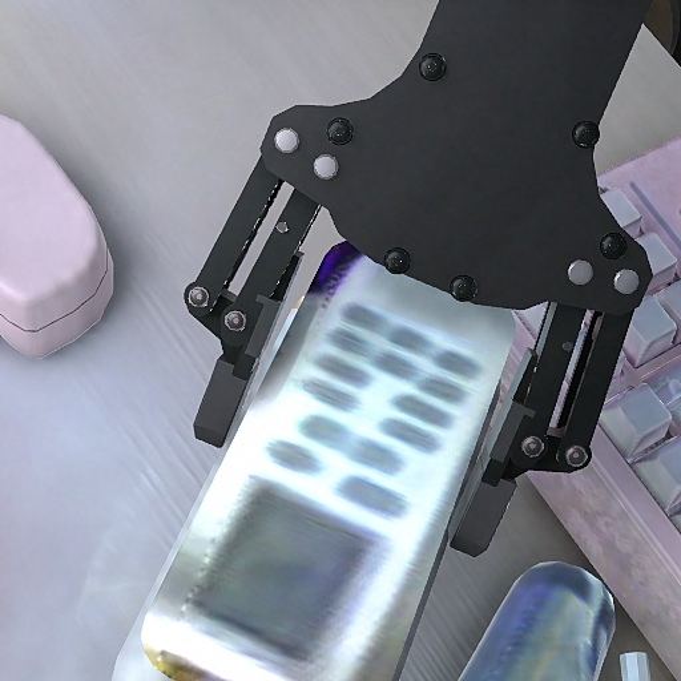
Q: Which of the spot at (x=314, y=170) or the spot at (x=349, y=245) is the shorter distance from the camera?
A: the spot at (x=314, y=170)
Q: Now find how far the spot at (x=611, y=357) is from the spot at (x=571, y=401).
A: roughly 2.1 cm
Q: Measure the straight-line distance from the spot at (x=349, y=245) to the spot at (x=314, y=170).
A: roughly 5.4 cm
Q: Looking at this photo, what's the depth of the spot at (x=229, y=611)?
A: roughly 29.4 cm
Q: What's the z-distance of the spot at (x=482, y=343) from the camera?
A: roughly 34.9 cm
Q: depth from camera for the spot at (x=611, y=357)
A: roughly 31.2 cm
